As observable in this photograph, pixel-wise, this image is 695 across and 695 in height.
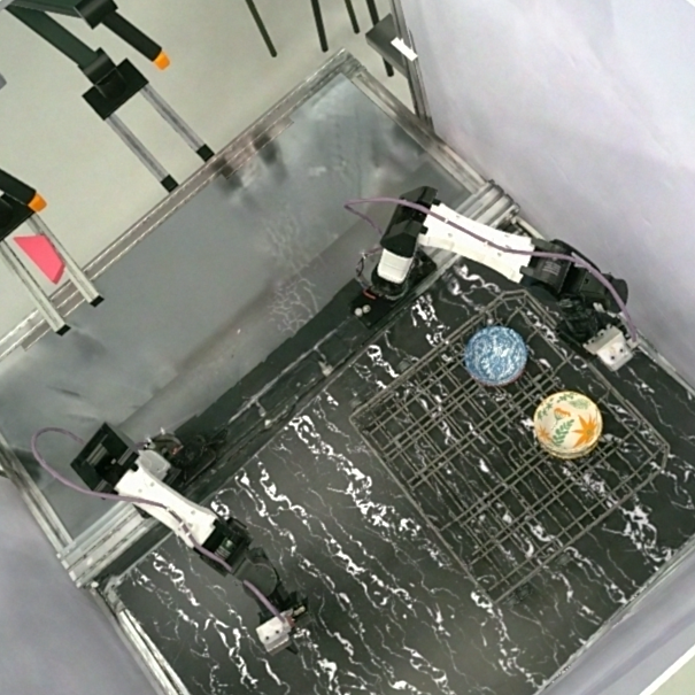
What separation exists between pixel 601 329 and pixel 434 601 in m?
0.61

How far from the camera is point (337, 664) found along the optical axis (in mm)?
1676

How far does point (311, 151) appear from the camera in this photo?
2022 millimetres

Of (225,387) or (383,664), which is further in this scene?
(225,387)

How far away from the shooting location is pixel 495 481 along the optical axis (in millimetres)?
1715

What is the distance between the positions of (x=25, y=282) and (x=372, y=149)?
86.4 cm

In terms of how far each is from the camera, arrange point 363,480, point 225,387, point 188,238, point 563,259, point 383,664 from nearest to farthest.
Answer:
point 563,259 → point 383,664 → point 363,480 → point 225,387 → point 188,238

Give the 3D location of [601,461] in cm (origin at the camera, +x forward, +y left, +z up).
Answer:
(167.6, -48.6, -21.7)

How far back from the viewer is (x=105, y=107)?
7.117ft

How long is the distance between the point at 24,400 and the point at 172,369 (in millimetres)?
355

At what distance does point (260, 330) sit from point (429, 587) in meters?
0.65

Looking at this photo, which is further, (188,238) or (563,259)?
(188,238)

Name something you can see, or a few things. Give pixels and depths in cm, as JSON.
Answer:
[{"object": "dark wire dish rack", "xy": [409, 369], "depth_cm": 171.5}, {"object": "blue marbled bowl", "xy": [496, 357], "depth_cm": 174.8}, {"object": "cream bowl", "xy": [570, 418], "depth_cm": 167.8}]

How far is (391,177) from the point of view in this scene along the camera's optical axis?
1.96 meters

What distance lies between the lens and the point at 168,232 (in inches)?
80.21

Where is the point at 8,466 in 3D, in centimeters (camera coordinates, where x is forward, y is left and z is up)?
(194.9, 74.9, -26.4)

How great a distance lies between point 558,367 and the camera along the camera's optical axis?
1.72 meters

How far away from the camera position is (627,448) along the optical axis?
1682 mm
